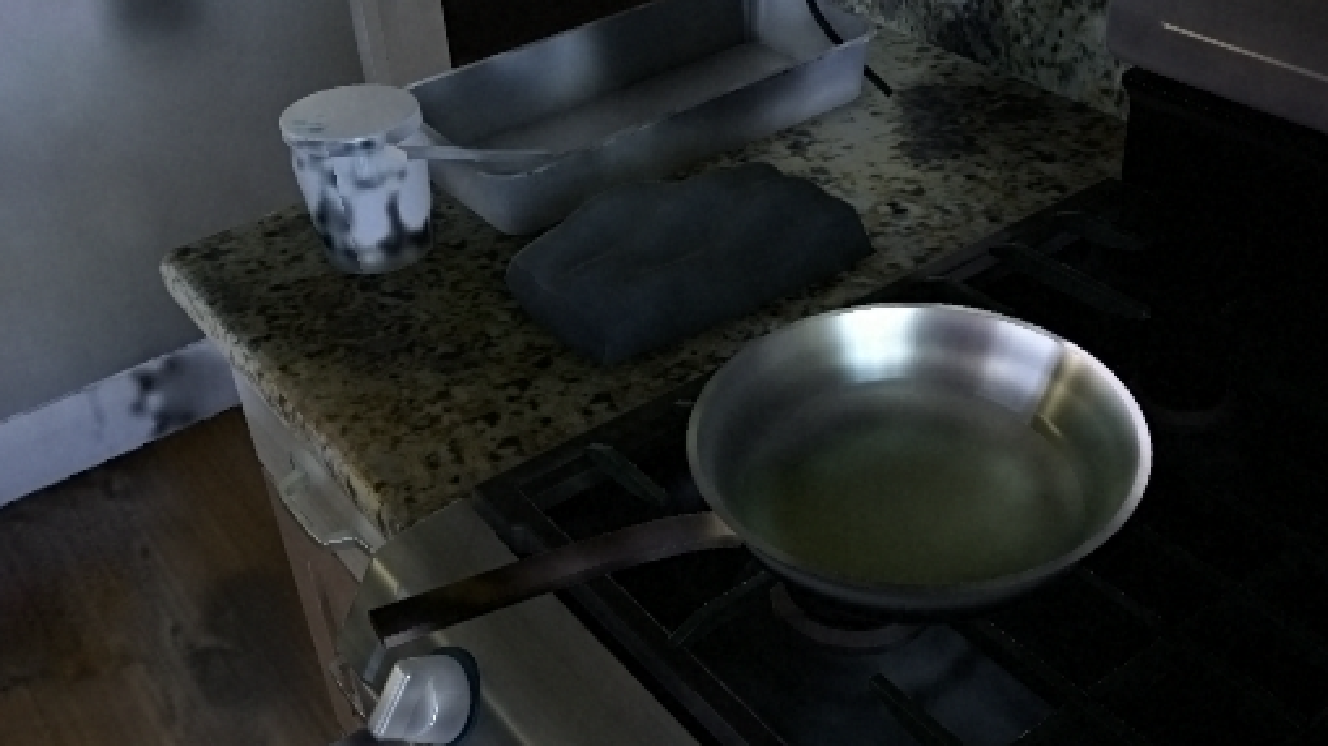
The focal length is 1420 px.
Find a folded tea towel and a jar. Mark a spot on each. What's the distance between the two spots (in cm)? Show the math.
Folded tea towel: pixel (637, 269), depth ≈ 89.6 cm
Jar: pixel (361, 217), depth ≈ 94.8 cm
Difference across the image ≈ 18.8 cm
Depth difference = 94.8 − 89.6 = 5.2 cm
Straight-line distance = √(difference across the image² + depth difference²) = √(18.8² + 5.2²) = 19.5 cm
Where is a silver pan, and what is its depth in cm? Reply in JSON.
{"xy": [820, 410], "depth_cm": 74.5}
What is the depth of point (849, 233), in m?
0.93
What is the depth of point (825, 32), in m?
1.13
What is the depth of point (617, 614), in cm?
66.9
